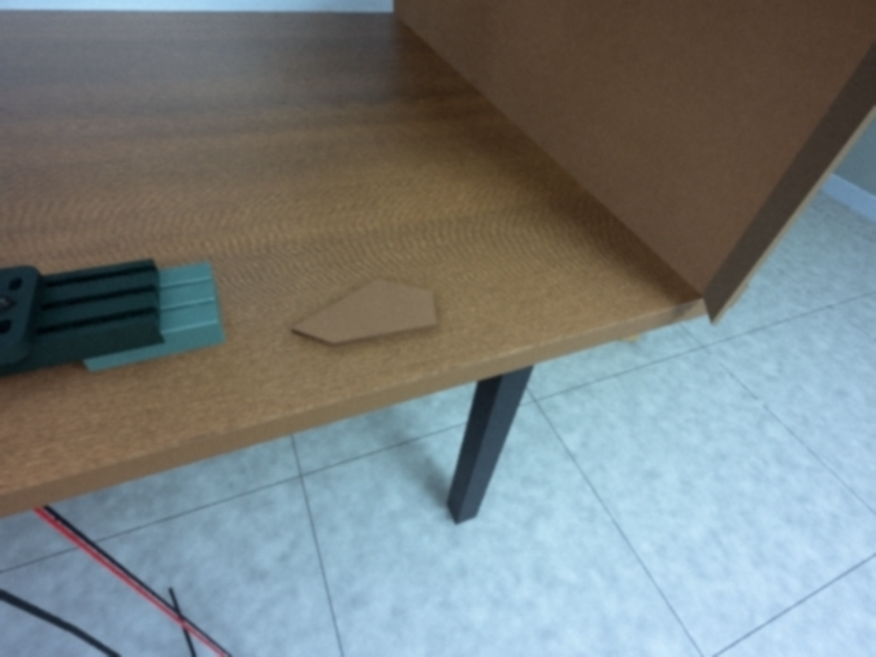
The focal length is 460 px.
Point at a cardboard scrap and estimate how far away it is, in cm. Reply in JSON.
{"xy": [368, 311], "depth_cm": 32.7}
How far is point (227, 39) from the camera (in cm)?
71.9
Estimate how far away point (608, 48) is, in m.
0.43
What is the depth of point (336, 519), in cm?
95.0
